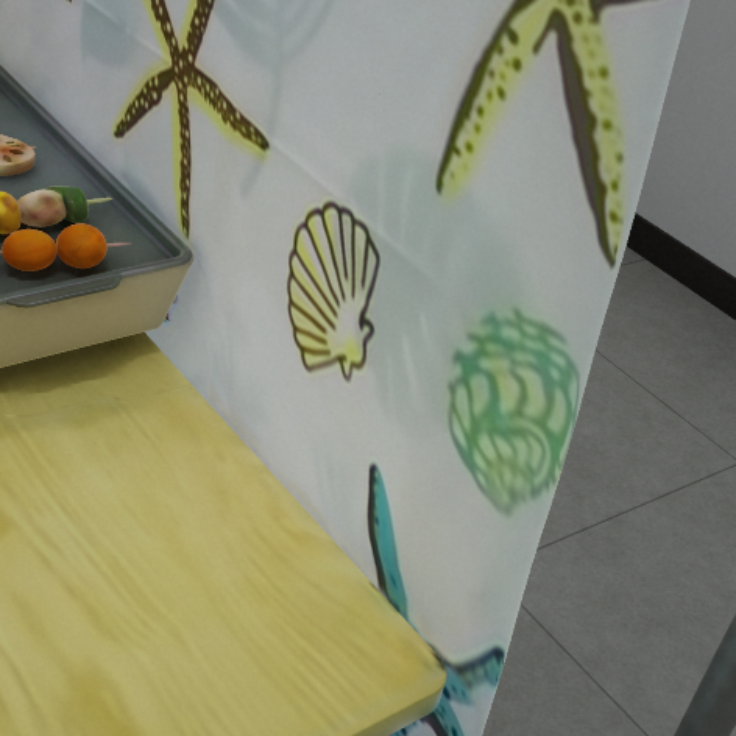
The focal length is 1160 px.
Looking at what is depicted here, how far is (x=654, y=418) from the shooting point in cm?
214.9

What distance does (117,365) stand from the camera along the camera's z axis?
0.789 meters

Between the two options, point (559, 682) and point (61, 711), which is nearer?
point (61, 711)

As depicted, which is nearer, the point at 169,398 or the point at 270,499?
the point at 270,499

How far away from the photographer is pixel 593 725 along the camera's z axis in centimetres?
154.6

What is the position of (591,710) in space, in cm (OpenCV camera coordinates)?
(30.1, 46.1, 156.7)

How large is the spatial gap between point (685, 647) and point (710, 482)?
0.411 metres

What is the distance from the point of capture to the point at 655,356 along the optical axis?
7.632ft

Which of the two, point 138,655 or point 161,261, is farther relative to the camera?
point 161,261

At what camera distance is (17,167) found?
842mm

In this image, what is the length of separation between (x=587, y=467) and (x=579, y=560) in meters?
0.238

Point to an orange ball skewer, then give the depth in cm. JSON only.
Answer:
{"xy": [38, 253], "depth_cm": 73.0}

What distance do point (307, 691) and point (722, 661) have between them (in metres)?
0.207

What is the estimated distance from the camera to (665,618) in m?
1.732

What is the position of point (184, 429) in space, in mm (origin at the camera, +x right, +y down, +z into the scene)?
(-119, 40, 746)

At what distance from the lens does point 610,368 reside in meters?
2.262

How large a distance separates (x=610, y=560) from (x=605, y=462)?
0.246 m

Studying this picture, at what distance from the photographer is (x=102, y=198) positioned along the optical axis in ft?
2.675
